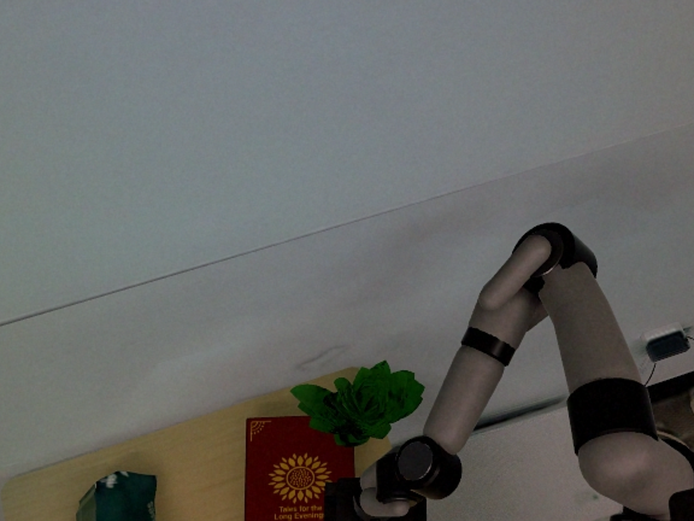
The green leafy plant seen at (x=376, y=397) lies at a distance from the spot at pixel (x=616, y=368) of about 56 cm.
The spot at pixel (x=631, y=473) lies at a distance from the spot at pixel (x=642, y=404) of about 8 cm.
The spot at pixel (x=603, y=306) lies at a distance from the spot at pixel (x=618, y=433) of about 16 cm.
